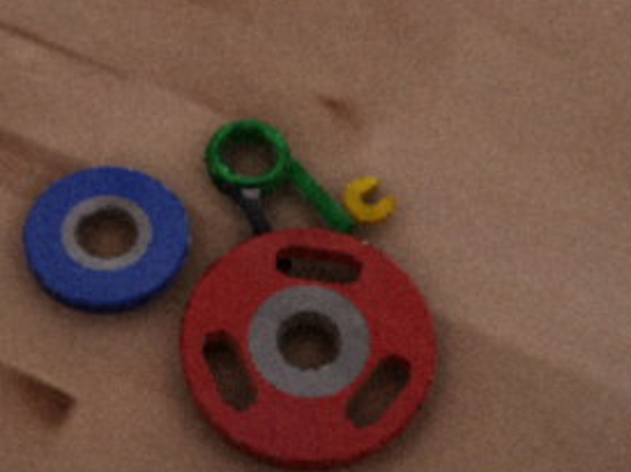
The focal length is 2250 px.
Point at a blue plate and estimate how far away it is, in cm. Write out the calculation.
Pixel: (51, 245)
Edges: (23, 240), (188, 240)
Apparent size = 188 − 23 = 165 px
Real size ≈ 6.3 cm
Depth = focal length × real size ÷ apparent size = 2250 × 6.3 ÷ 165 = 85.9 cm
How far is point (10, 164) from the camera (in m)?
0.899
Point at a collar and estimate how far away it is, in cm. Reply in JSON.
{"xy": [219, 141], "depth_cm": 89.7}
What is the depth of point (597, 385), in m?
0.850
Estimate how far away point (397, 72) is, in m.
0.943
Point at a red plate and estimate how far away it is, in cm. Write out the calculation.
Pixel: (394, 305)
Edges: (179, 349), (435, 349)
Apparent size = 435 − 179 = 256 px
Real size ≈ 9.5 cm
Depth = focal length × real size ÷ apparent size = 2250 × 9.5 ÷ 256 = 83.5 cm
